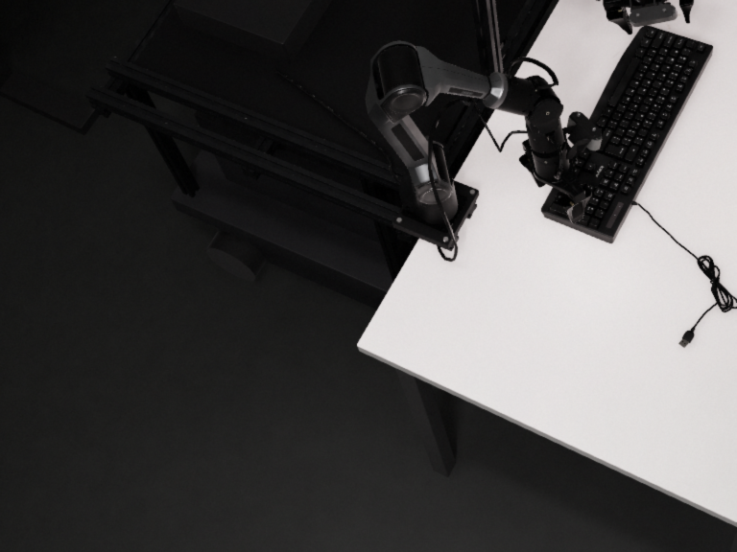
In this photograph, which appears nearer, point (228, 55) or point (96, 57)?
point (228, 55)

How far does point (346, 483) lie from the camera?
9.730 feet

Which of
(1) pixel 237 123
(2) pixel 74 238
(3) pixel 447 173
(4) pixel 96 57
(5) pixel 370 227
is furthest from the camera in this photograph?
(4) pixel 96 57

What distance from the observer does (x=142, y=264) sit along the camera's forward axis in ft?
10.843

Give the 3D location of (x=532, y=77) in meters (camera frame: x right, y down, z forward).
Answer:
(0.261, -0.318, 2.083)

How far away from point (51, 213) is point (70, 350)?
1.336ft

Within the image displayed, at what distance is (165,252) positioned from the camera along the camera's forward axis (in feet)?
10.861

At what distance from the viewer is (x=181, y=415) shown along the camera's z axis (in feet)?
10.186

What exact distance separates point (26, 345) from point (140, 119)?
945 mm

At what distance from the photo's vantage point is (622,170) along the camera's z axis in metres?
2.322

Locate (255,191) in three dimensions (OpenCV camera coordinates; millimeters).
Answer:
(-263, -198, 3046)

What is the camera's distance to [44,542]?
301.8cm

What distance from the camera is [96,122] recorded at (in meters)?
3.525

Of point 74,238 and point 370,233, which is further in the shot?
point 74,238

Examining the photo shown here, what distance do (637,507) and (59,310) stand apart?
1.492 meters

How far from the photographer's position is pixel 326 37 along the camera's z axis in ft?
8.490

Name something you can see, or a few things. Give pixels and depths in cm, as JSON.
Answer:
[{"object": "keyboard usb cable", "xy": [710, 273], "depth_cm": 222.9}]

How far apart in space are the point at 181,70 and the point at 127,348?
868 mm
